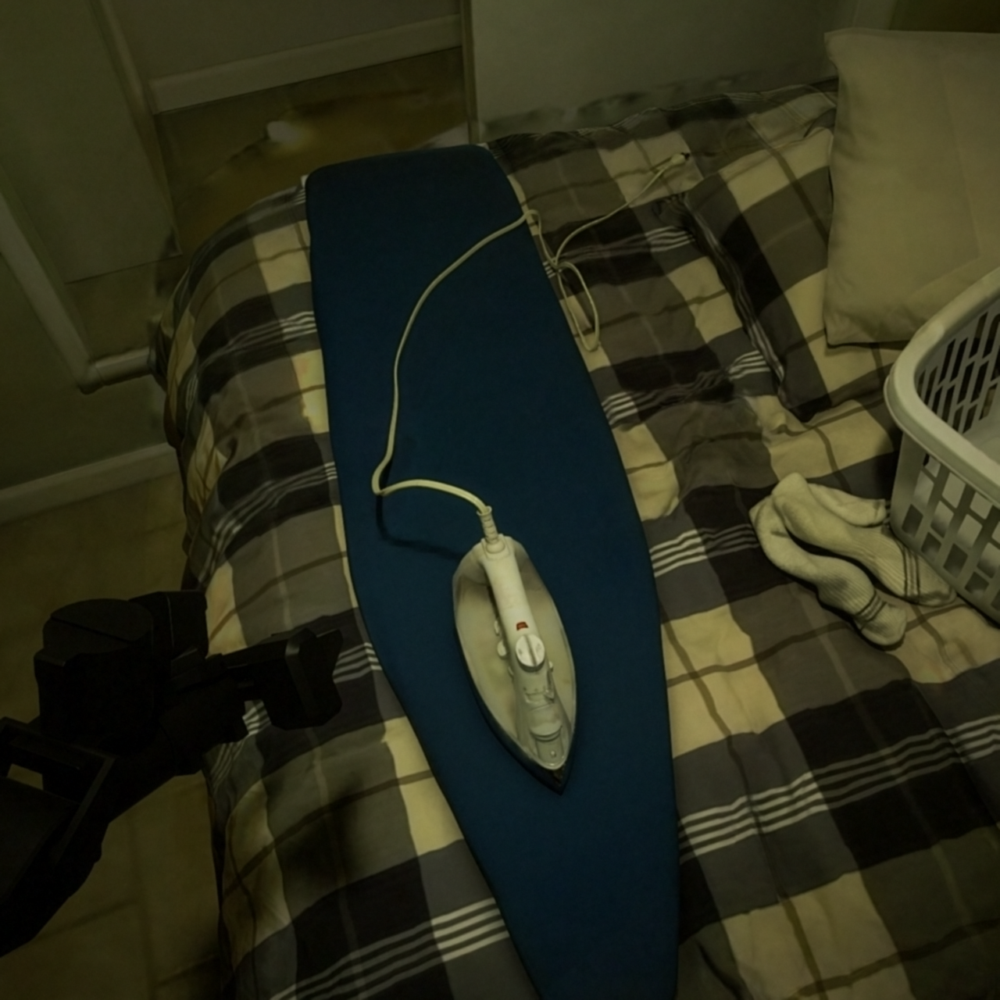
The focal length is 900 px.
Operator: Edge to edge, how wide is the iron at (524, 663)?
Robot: 11 cm
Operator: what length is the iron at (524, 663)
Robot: 26 cm
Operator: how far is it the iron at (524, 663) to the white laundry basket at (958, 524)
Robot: 51 cm
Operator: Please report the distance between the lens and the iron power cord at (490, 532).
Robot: 90 cm
